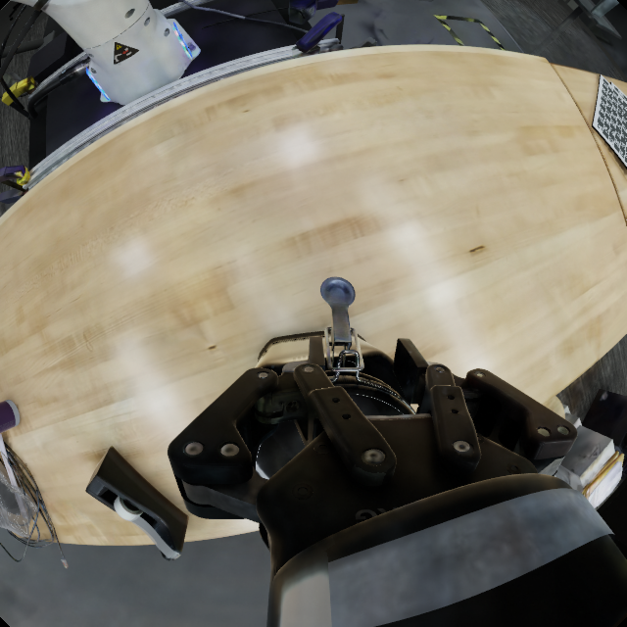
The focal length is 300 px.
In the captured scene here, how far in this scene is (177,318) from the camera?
1.037ft

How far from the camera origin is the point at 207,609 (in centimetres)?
49.8

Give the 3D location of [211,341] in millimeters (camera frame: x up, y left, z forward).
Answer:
(-31, 113, 319)

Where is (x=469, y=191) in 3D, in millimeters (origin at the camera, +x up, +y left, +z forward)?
(157, -201, 329)

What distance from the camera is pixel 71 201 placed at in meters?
0.302

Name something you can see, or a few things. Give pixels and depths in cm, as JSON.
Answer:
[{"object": "black tape dispenser", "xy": [168, 528], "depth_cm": 27.8}]

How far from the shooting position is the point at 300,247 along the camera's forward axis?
321 mm

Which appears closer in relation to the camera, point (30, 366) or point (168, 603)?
point (30, 366)

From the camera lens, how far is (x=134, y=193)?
1.010 feet

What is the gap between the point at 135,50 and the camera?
0.774 ft

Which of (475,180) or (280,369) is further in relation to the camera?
(475,180)

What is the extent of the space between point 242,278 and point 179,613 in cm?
89.6

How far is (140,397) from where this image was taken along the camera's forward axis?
316mm

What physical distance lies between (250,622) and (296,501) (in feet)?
2.963

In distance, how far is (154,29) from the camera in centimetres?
23.2

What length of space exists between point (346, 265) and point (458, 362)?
0.182 meters

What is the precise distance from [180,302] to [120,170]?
20.1cm

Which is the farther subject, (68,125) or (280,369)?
(68,125)
